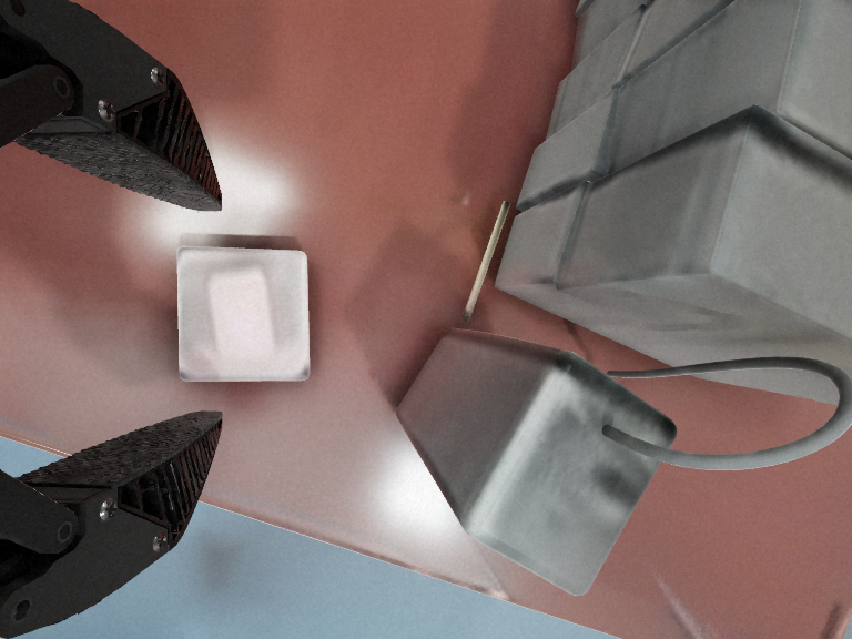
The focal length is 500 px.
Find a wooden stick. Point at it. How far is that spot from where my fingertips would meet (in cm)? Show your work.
Where the fingertips would meet: pixel (222, 311), depth ≈ 19.3 cm
Wooden stick: pixel (480, 277), depth ≈ 24.5 cm
Forward = object depth − fingertip depth = 24.5 − 19.3 = 5.2 cm
Right of the fingertips ≈ 10.5 cm
Down from the fingertips ≈ -1.7 cm
Straight-line distance = √(forward² + right² + down²) = √(5.2² + 10.5² + (-1.7)²) = 11.8 cm
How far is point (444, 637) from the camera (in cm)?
104.1
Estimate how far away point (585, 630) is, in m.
1.101
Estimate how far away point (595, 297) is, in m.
0.174
